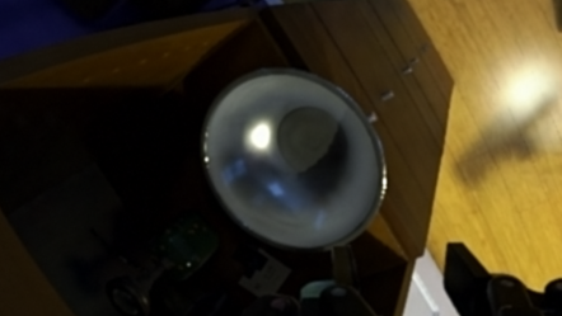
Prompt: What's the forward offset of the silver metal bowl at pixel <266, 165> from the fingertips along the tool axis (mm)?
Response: 326 millimetres

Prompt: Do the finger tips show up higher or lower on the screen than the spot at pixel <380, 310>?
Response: higher

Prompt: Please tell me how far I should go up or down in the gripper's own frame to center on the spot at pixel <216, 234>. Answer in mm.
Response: down: 132 millimetres

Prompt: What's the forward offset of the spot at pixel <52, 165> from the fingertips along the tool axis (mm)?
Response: 259 millimetres

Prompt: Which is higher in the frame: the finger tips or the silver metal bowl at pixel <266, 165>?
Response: the silver metal bowl at pixel <266, 165>

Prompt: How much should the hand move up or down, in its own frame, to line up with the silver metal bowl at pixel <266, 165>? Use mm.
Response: down: 27 millimetres

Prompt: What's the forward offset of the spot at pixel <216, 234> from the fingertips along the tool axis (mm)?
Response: 373 millimetres

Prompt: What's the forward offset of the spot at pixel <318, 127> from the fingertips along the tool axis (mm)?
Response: 305 millimetres

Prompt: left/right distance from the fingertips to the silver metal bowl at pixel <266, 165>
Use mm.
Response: left: 93 millimetres

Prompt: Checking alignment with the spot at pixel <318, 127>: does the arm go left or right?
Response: left

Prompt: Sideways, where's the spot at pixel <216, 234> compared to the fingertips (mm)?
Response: left: 173 millimetres

